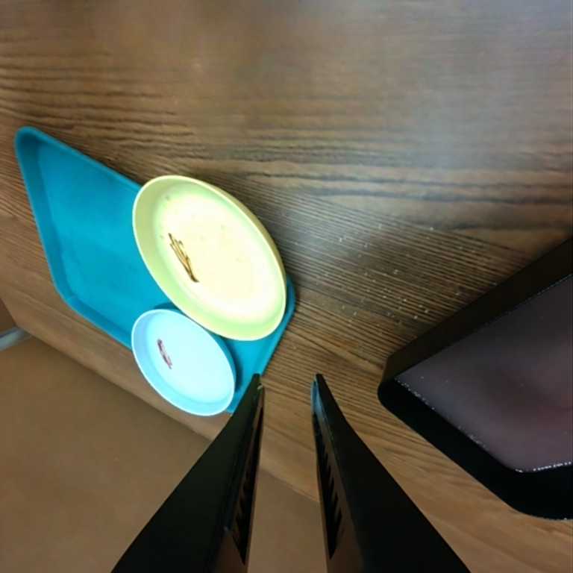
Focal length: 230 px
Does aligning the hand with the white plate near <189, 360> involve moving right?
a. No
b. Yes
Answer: a
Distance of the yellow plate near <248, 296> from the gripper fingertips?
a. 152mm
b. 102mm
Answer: a
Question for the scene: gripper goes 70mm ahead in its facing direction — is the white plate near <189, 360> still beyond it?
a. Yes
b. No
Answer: a
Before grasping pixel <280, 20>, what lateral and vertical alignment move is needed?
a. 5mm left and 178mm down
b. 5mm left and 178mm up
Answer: b
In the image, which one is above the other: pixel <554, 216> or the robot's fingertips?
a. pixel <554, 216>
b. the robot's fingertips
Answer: a
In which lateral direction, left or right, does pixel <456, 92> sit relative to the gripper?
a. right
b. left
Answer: a
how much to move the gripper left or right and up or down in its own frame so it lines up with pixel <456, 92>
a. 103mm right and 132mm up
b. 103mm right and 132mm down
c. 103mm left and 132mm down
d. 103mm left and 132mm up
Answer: a
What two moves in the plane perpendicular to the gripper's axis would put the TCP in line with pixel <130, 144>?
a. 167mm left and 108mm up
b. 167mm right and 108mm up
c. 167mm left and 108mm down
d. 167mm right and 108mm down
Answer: a
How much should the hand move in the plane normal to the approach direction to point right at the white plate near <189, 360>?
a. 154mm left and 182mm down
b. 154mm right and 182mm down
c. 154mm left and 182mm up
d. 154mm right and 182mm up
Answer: a
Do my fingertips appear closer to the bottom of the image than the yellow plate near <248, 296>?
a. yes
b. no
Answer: a
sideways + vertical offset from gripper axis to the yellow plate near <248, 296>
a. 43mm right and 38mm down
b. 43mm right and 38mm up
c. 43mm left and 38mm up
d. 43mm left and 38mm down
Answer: d
